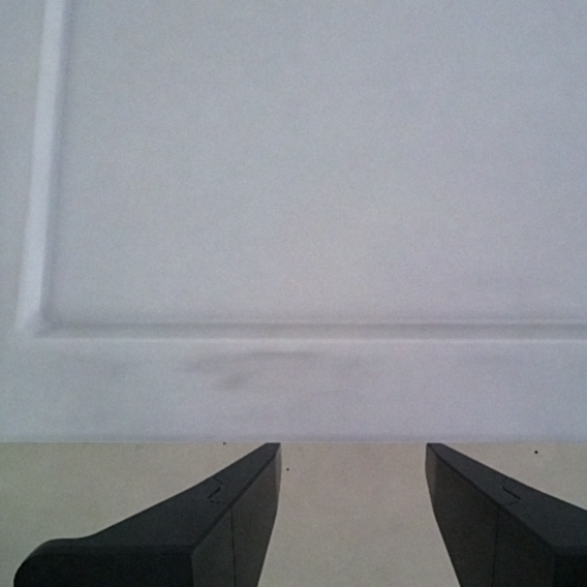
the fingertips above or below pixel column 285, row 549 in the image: above
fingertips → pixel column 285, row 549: 20 centimetres
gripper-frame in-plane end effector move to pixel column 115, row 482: left by 14 centimetres, down by 12 centimetres
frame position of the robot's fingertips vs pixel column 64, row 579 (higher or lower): higher
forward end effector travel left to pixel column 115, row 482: 14 centimetres
